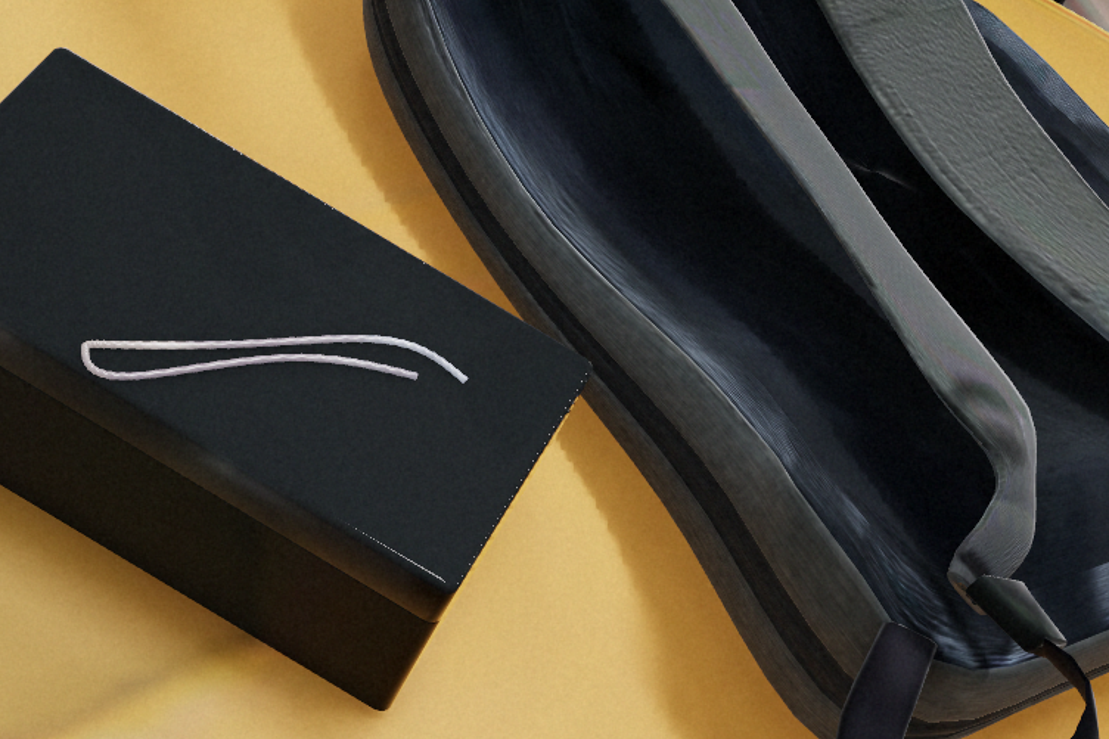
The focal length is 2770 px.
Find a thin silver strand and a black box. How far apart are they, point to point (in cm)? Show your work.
Thin silver strand: at (316, 341), depth ≈ 102.4 cm
Black box: at (74, 204), depth ≈ 102.5 cm
Offset in the image plane ≈ 10.3 cm
Depth offset = 102.5 - 102.4 = 0.1 cm
Straight-line distance = √(offset in the image plane² + depth offset²) = √(10.3² + 0.1²) = 10.3 cm
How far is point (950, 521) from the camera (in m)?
1.06
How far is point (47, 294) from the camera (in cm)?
99.3
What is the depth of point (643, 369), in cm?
112.0
